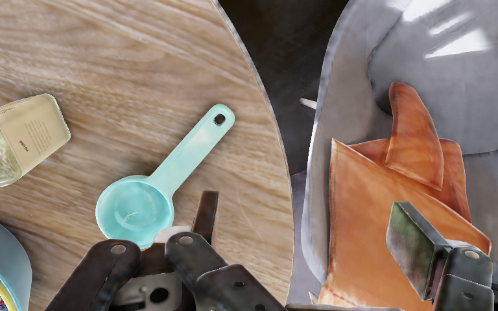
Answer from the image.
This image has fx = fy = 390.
Q: What left-right and up-down translation of the end effector aligns it with the teal measuring scoop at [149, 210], leaving depth alone?
A: Left: 11.1 centimetres, down: 8.6 centimetres.
Q: How far must I translate sideways so my jaws align with the spot at [182, 78]?
A: Left: 7.4 centimetres.
Q: How far does the spot at [226, 184] sit to either side of the jaws?
A: Left: 4.1 centimetres.
